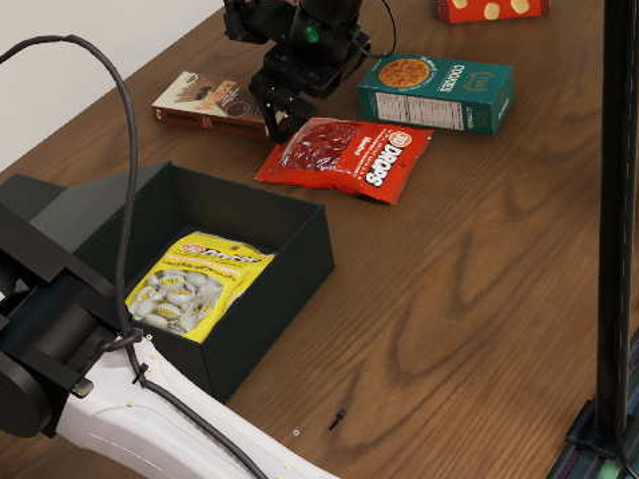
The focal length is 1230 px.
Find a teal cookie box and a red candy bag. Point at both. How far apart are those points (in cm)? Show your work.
Teal cookie box: at (487, 103), depth ≈ 132.0 cm
Red candy bag: at (321, 145), depth ≈ 131.1 cm
Gap across the image ≈ 18.3 cm
Depth gap = 132.0 - 131.1 = 0.9 cm
Straight-line distance = √(gap across the image² + depth gap²) = √(18.3² + 0.9²) = 18.3 cm
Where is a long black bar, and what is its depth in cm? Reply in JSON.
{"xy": [626, 130], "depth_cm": 77.3}
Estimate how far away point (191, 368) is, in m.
1.032
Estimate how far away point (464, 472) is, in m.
0.972
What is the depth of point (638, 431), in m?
0.964
